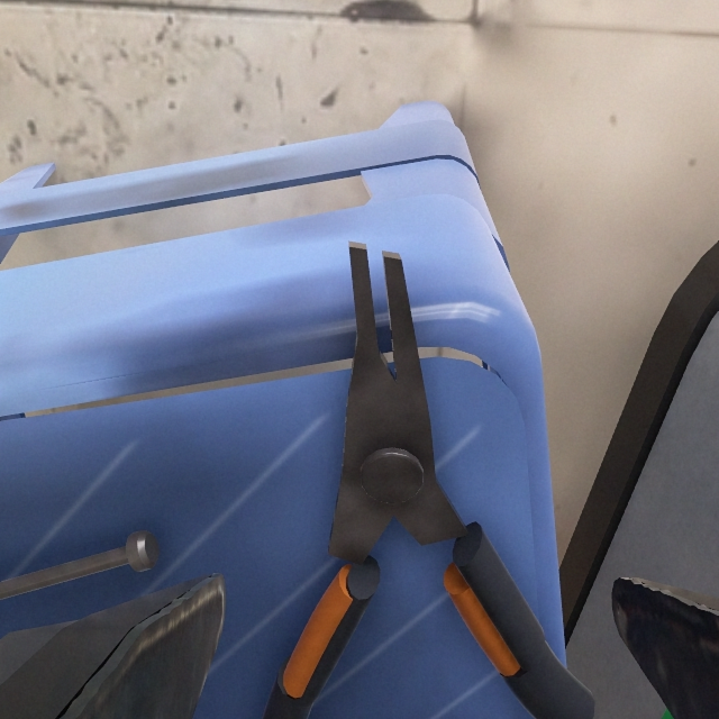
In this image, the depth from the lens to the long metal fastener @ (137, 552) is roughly 12.4 centimetres.
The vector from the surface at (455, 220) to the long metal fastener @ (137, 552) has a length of 10.7 centimetres.
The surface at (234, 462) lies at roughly 12.6 centimetres from the camera.
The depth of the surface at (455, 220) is 16.1 centimetres.
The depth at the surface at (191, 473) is 12.7 centimetres.
